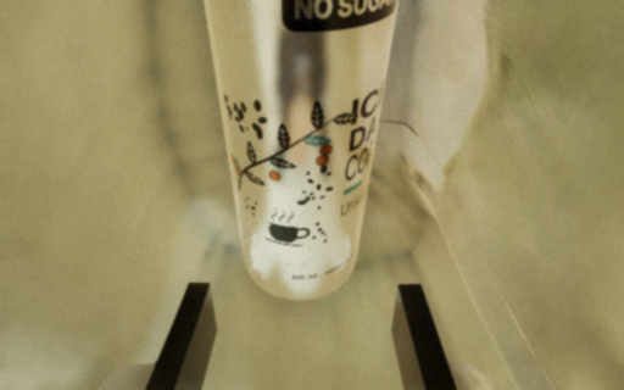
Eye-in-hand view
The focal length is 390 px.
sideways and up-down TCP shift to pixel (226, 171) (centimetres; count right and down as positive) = (-3.6, -1.6)
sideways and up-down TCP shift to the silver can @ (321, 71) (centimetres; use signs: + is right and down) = (0.5, -7.2)
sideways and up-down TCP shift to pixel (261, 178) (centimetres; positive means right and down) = (-1.4, -3.5)
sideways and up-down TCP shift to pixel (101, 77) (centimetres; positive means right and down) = (-5.9, -6.8)
